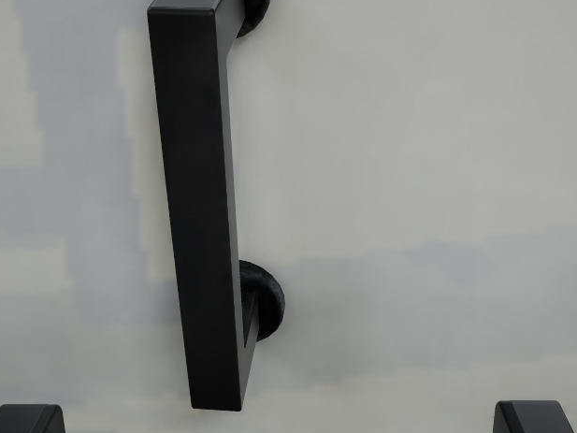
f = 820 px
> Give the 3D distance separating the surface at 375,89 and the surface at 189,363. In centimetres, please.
6.6
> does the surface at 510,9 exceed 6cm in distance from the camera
Yes.
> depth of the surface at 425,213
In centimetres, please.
17.5
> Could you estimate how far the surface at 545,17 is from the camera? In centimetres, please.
15.0
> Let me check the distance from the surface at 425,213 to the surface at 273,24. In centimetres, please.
5.2
